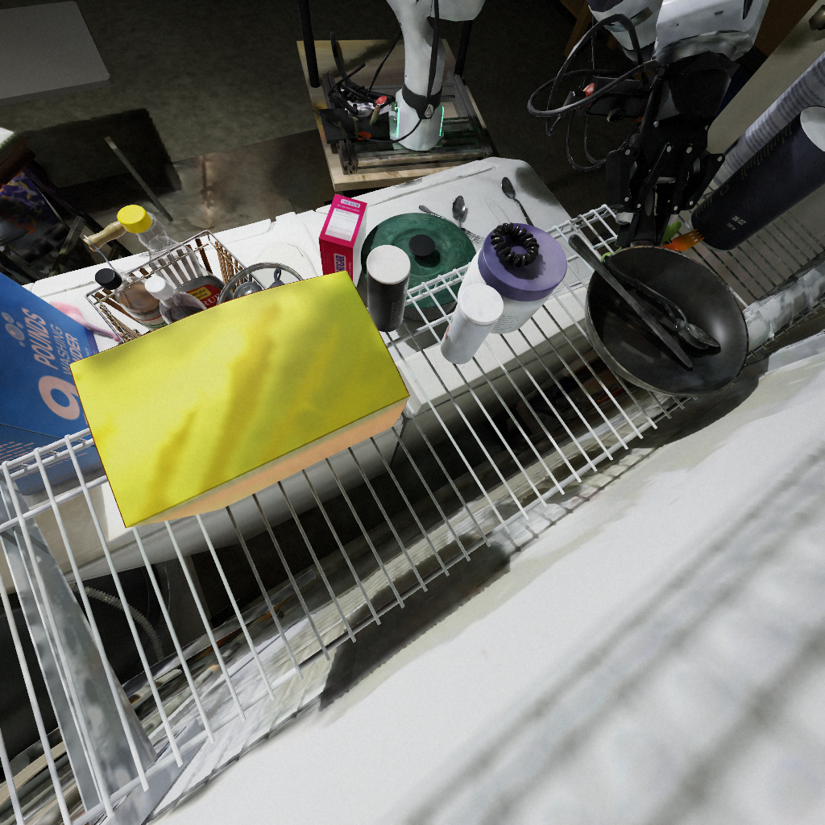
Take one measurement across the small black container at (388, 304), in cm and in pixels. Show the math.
True size ≈ 9.2 cm
Edge pixels: (388, 244), (388, 331)
Apparent size = 331 - 244 = 87 px
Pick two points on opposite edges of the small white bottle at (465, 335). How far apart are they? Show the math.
True size ≈ 4.0 cm
Edge pixels: (447, 326), (481, 344)
Apparent size = sqrt((481 - 447)^2 + (344 - 326)^2) = 38 px
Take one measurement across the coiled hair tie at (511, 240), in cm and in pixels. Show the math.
True size ≈ 5.0 cm
Edge pixels: (497, 226), (533, 262)
Apparent size = sqrt((533 - 497)^2 + (262 - 226)^2) = 51 px
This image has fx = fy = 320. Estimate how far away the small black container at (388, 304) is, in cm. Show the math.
Depth = focal length * true size / apparent size = 320 * 9.2 / 87 = 33.8 cm
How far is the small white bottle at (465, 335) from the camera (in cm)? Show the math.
Depth = focal length * true size / apparent size = 320 * 4.0 / 38 = 33.7 cm
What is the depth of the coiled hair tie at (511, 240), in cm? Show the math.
Depth = focal length * true size / apparent size = 320 * 5.0 / 51 = 31.4 cm
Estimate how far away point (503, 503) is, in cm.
59.6
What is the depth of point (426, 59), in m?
0.842
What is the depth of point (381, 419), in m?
0.254
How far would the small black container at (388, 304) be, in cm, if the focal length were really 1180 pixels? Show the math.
Depth = focal length * true size / apparent size = 1180 * 9.2 / 87 = 124.8 cm
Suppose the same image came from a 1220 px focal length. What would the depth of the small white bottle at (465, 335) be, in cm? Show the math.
Depth = focal length * true size / apparent size = 1220 * 4.0 / 38 = 128.4 cm
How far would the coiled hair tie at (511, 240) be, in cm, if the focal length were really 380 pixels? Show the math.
Depth = focal length * true size / apparent size = 380 * 5.0 / 51 = 37.3 cm
